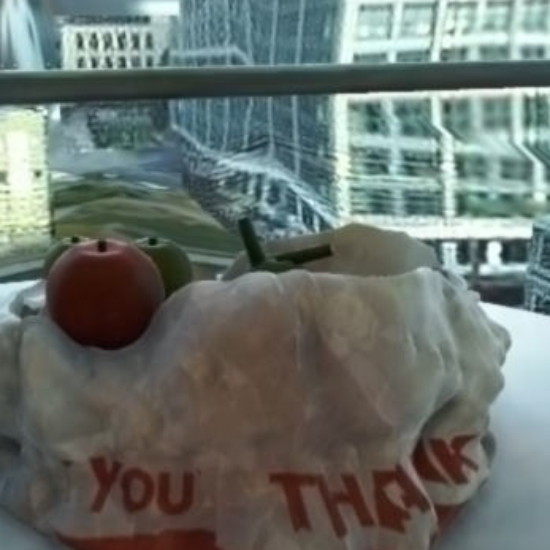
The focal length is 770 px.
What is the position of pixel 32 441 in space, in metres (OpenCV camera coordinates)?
(-0.123, 0.084, 0.380)

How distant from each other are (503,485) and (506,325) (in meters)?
0.247

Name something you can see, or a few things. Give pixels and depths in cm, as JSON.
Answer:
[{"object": "green vegetable", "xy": [257, 260], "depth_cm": 47.1}, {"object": "red fruit", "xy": [113, 273], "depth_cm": 39.5}]

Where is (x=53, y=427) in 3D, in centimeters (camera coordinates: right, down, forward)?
(-10.9, 7.5, 36.8)

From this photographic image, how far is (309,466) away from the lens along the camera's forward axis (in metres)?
0.371

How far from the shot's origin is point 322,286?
38.7 centimetres

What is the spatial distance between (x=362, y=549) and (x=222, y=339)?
11.6 centimetres

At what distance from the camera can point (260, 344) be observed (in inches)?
14.73

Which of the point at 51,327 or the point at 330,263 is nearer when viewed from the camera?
the point at 51,327

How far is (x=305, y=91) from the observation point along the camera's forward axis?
946 millimetres

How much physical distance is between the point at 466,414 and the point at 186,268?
18.3 cm

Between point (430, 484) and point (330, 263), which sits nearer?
point (430, 484)

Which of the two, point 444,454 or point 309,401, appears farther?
point 444,454

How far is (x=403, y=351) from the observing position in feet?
1.240

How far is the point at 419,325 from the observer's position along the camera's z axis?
386mm

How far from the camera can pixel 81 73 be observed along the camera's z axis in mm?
838

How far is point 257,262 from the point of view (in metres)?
0.471

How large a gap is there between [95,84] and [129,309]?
0.517 m
